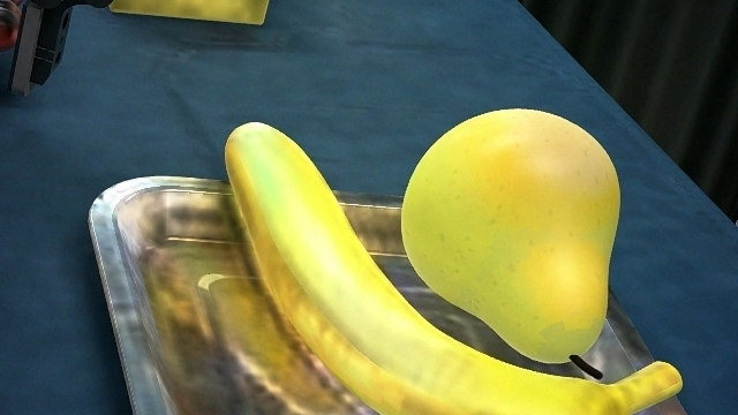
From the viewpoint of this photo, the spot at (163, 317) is 61 cm away.
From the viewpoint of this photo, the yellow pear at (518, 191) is 60 cm away.
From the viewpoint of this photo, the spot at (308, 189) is 62 cm away.
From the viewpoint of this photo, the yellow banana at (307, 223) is 61 cm away.
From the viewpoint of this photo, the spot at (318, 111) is 76 cm away.
